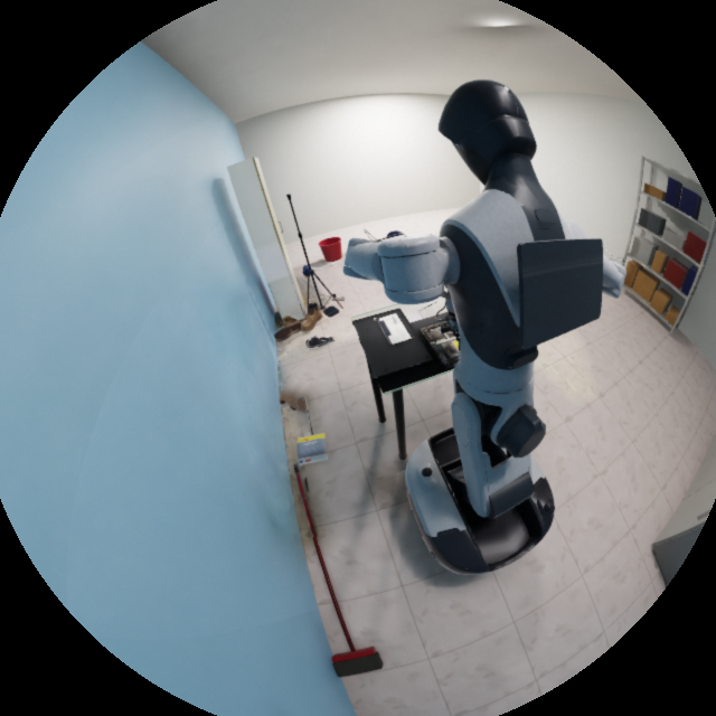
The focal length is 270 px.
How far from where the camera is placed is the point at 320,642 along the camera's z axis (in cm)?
69.9

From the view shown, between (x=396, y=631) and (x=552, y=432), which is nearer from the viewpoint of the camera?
(x=396, y=631)

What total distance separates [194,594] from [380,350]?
1031 millimetres

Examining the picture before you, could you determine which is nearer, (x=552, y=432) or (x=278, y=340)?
(x=552, y=432)

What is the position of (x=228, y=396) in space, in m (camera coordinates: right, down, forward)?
(-0.576, 0.172, 1.078)

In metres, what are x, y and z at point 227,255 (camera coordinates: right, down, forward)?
(-0.910, -0.715, 1.604)

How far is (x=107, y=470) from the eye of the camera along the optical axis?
12.75 inches

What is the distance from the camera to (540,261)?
32.2cm

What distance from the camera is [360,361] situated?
2101 millimetres

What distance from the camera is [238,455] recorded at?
0.966m

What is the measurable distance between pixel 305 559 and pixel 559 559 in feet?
4.516

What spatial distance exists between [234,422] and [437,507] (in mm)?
932

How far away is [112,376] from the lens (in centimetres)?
42.3

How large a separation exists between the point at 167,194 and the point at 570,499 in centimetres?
258.6

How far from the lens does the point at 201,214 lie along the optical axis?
1.217 m

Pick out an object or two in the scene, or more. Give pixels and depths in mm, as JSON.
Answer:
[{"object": "red broom", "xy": [371, 656], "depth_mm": 655}]

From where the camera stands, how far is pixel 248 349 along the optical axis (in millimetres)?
1585

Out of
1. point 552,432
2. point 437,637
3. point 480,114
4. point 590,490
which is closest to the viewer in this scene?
point 480,114
